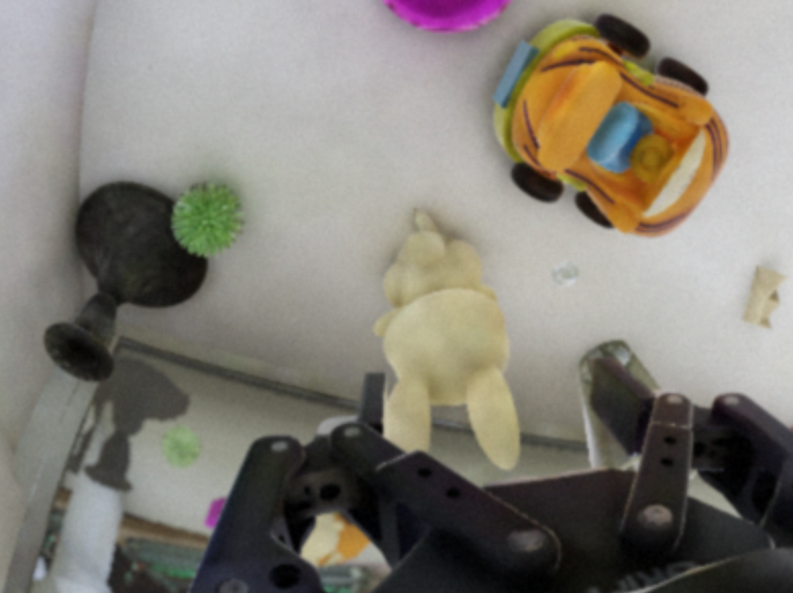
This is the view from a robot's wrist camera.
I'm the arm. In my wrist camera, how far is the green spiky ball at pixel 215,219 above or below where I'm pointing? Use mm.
up: 57 mm
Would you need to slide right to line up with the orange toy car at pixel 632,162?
yep
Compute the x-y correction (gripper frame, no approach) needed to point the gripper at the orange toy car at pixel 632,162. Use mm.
right: 71 mm, up: 86 mm
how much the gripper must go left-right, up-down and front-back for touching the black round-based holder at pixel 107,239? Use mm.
left: 204 mm, up: 48 mm, forward: 75 mm
